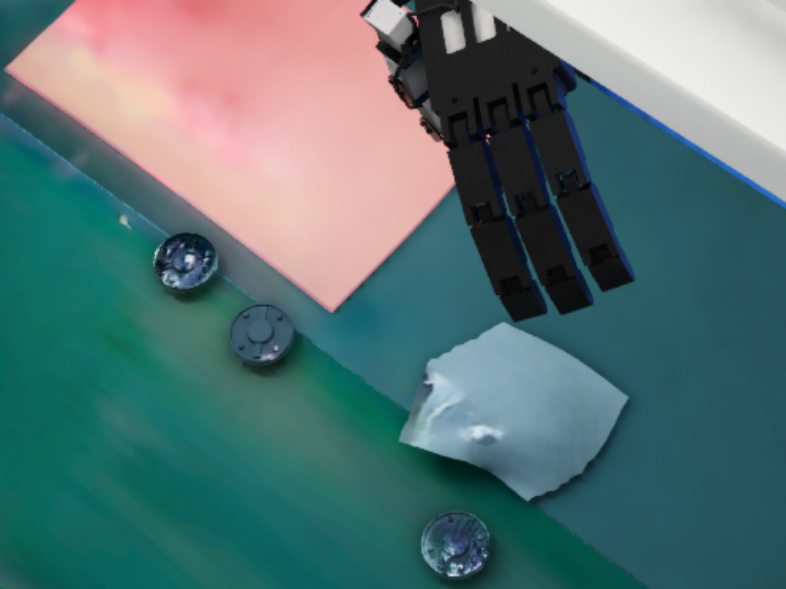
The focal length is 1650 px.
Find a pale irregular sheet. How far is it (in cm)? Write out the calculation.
Pixel: (502, 408)
Edges: (426, 369), (599, 450)
Span in pixels = √((599 − 426)² + (450 − 369)²) = 191 px
True span ≈ 20.4 cm
Depth = focal length × true span ÷ span in pixels = 1650 × 20.4 ÷ 191 = 176.2 cm
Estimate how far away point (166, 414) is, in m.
1.756
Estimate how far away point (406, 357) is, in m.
1.772
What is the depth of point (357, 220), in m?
1.837
